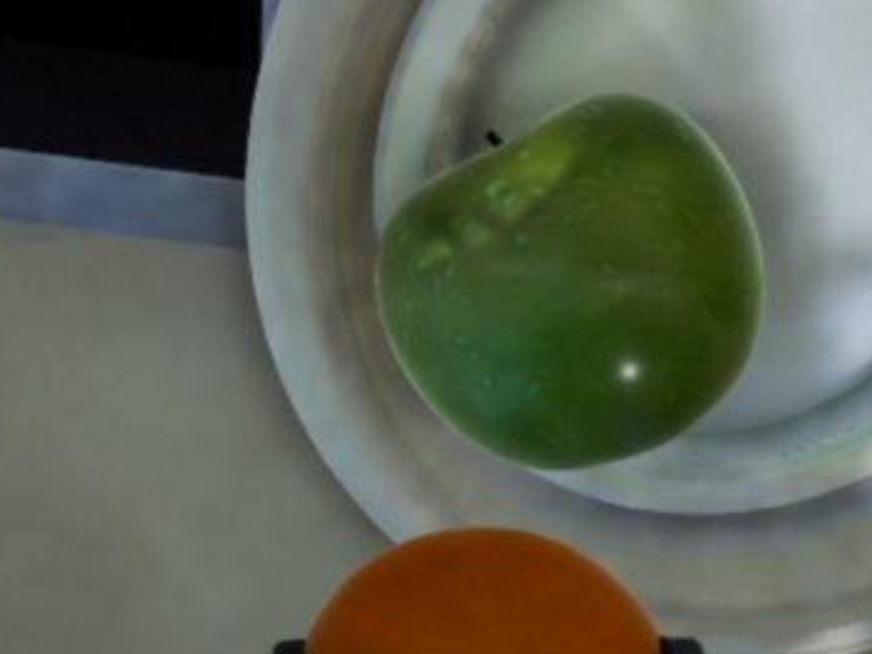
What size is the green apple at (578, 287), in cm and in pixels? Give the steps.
True size ≈ 6.7 cm
Opposite edges: (394, 352), (755, 225)
Size in pixels = √((755 - 394)² + (352 - 225)²) = 383 px
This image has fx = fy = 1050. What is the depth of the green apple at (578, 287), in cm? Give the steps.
Distance = focal length · true size / size in pixels = 1050 · 6.7 / 383 = 18.4 cm
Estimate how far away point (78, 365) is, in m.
0.256
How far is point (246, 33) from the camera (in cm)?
79.5
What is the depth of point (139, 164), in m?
0.233
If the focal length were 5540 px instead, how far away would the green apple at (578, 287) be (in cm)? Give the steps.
Distance = focal length · true size / size in pixels = 5540 · 6.7 / 383 = 96.9 cm
